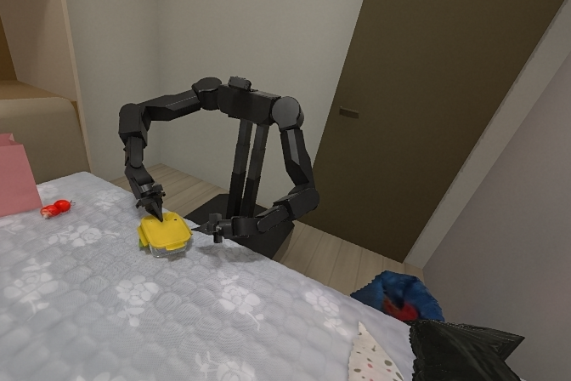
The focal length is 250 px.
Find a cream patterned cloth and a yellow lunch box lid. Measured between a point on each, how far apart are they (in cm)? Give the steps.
Cream patterned cloth: pixel (371, 361), depth ≈ 68.3 cm
Yellow lunch box lid: pixel (181, 232), depth ≈ 94.1 cm
Gap in the image plane ≈ 66.3 cm
Depth gap = 94.1 − 68.3 = 25.8 cm
Straight-line distance = √(gap in the image plane² + depth gap²) = √(66.3² + 25.8²) = 71.1 cm
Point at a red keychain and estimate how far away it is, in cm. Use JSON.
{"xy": [51, 208], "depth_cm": 97.0}
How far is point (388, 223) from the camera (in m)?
1.876
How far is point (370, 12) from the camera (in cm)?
146.8
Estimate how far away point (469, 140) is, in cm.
148.8
